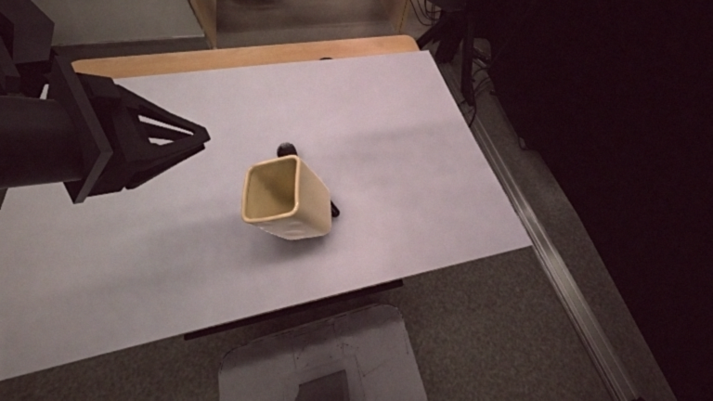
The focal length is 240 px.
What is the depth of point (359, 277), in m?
0.36
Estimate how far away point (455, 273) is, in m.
0.99
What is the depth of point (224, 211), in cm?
38.3
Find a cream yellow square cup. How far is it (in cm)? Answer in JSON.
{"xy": [300, 198], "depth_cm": 27.2}
